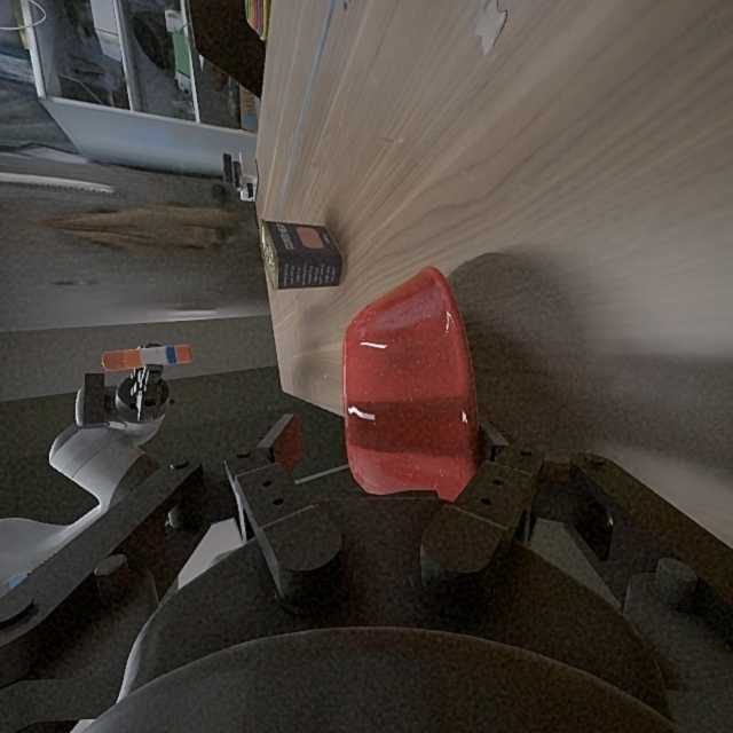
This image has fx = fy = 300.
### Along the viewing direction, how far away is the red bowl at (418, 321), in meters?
0.136 m

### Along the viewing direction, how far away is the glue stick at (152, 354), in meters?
0.430 m

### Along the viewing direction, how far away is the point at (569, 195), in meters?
0.136 m

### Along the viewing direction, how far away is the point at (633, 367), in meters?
0.123 m

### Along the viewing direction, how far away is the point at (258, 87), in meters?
0.795 m

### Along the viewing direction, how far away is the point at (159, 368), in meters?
0.438 m

